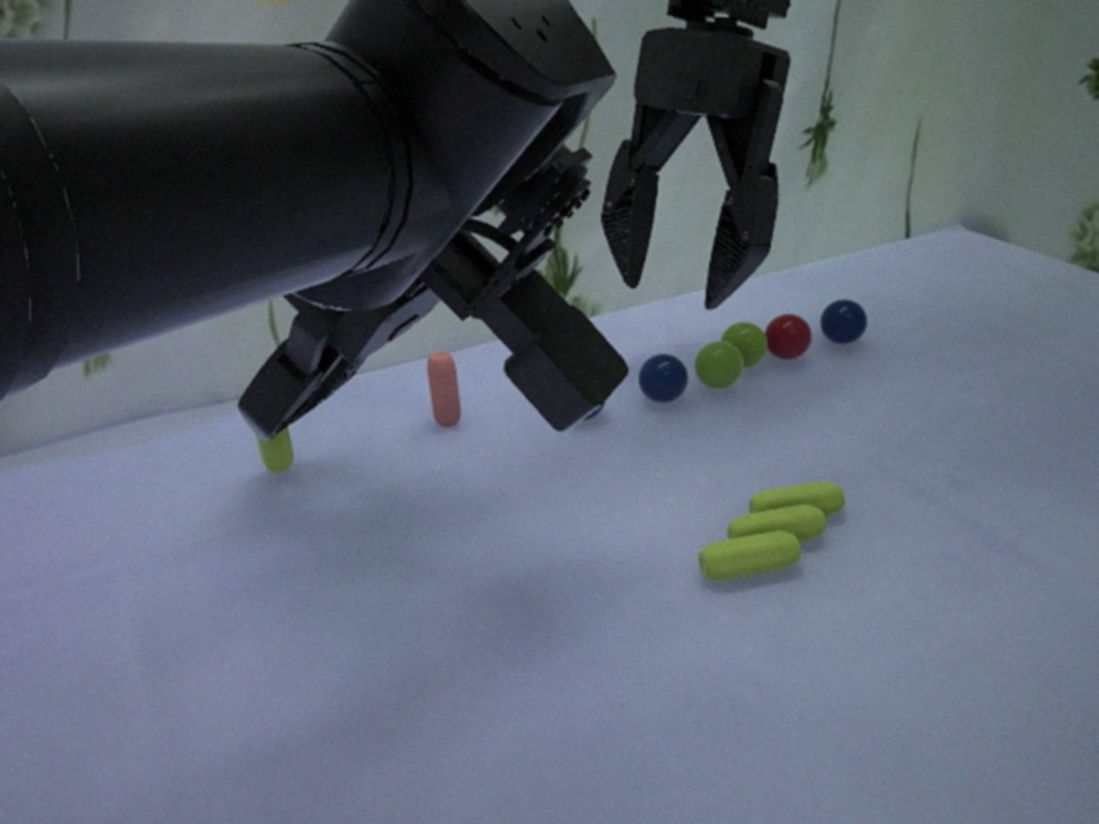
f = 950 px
The span of the green ball near (710, 364) from edge to edge is three centimetres.
A straight line from the red ball near (787, 332) to the green ball near (710, 364) would be seven centimetres long.
The photo places the red ball near (787, 332) at a depth of seventy centimetres.
